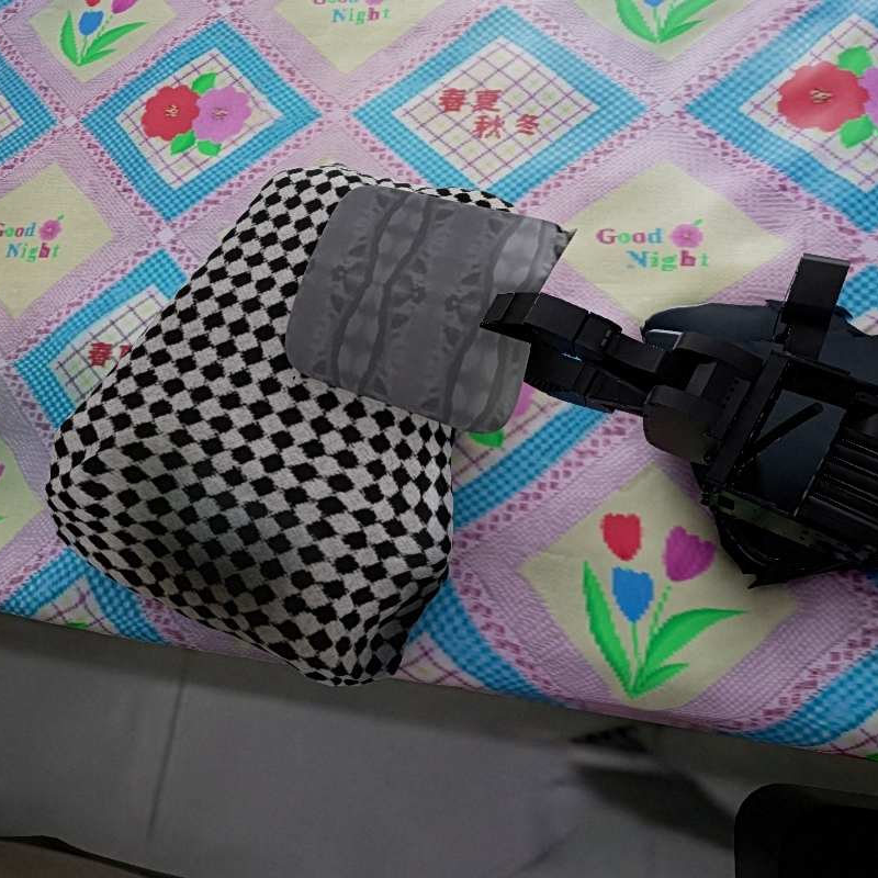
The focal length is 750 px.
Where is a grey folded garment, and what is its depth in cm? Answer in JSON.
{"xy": [367, 338], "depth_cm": 57.2}
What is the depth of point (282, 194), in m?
0.65
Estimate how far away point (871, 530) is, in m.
0.41
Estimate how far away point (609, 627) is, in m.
0.62
